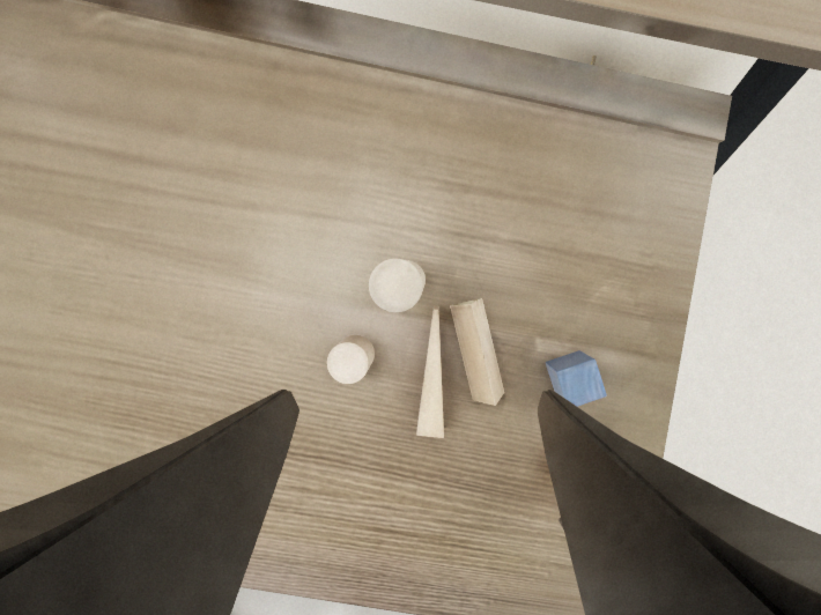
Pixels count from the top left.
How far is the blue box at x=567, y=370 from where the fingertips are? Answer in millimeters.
roughly 188 mm
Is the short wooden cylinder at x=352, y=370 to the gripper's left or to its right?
left
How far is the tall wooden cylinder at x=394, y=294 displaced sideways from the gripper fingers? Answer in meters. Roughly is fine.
left 0.02 m
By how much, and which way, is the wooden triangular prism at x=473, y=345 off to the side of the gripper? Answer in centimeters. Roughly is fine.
right 3 cm
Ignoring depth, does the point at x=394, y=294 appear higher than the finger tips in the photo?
yes
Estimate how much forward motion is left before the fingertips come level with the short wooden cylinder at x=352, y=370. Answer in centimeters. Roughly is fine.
roughly 10 cm
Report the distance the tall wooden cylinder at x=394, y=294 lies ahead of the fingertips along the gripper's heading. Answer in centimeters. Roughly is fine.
roughly 9 cm
